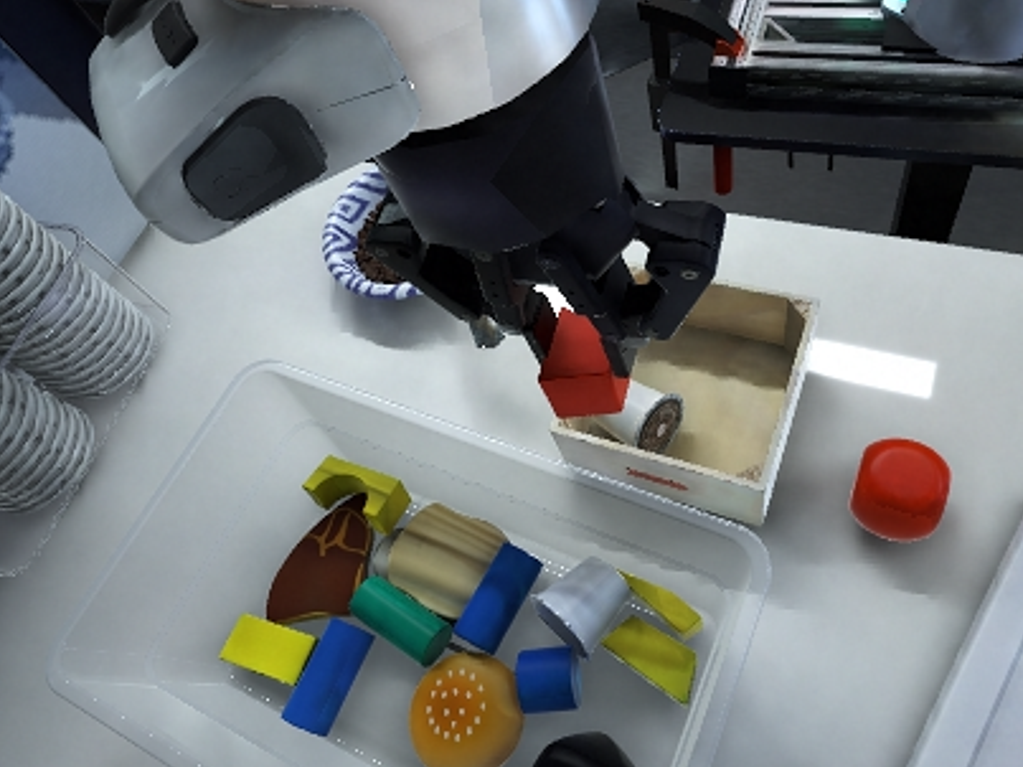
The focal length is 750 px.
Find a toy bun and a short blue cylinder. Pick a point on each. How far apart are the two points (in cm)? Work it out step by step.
Toy bun: pixel (491, 722), depth ≈ 41.8 cm
Short blue cylinder: pixel (554, 669), depth ≈ 41.2 cm
Difference across the image ≈ 4.8 cm
Depth difference = 41.8 − 41.2 = 0.6 cm
Straight-line distance = √(difference across the image² + depth difference²) = √(4.8² + 0.6²) = 4.8 cm
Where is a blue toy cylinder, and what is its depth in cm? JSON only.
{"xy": [343, 641], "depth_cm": 44.7}
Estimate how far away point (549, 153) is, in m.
0.203
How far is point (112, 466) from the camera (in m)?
0.580
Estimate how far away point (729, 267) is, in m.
0.561
